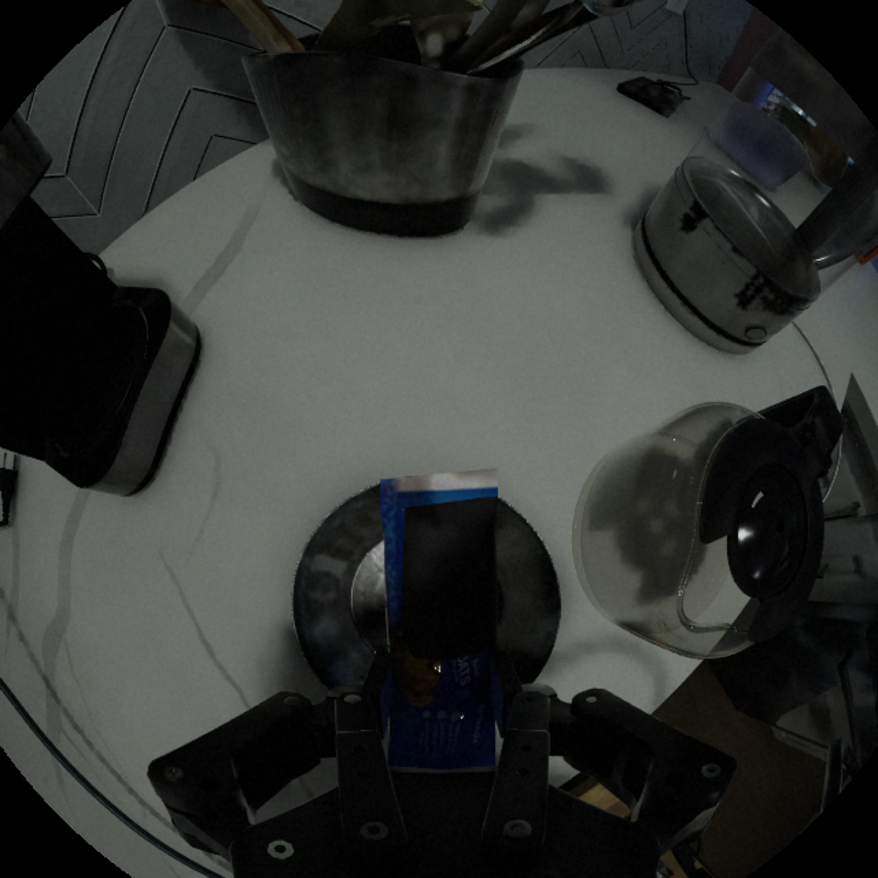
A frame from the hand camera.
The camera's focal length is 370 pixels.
Q1. Estimate the left/right move needed to align the gripper with the glass coffee pot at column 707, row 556. Report lengths in cm.
A1. 16.9 right

Q2. Based on the wrist camera image, which vertical direction must the end effector shift to point directly at the glass coffee pot?
A2. up

Q3. how far ahead along the gripper direction is the glass coffee pot
Report lengths in cm. Leave out the unit.
A3. 4.2

